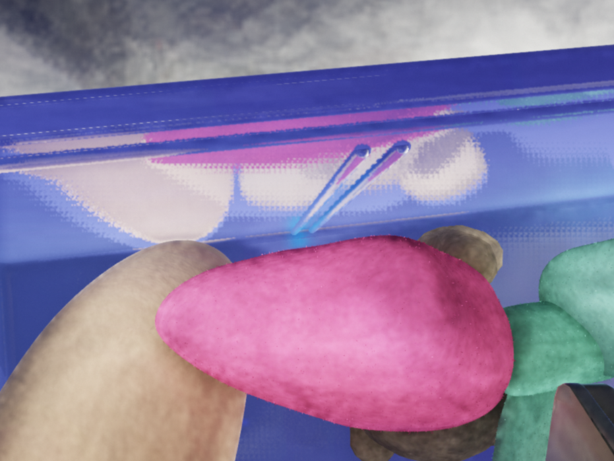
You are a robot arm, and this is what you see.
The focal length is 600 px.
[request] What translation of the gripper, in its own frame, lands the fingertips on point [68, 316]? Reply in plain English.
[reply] The TCP reaches point [68, 316] after a tool-frame translation of 1.9 inches left, 0.4 inches down and 1.6 inches forward.
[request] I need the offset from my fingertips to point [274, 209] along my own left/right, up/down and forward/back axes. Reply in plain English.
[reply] It needs 0.0 inches right, 0.6 inches up and 1.8 inches forward.
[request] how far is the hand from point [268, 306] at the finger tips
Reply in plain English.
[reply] I'd put it at 0.7 inches.
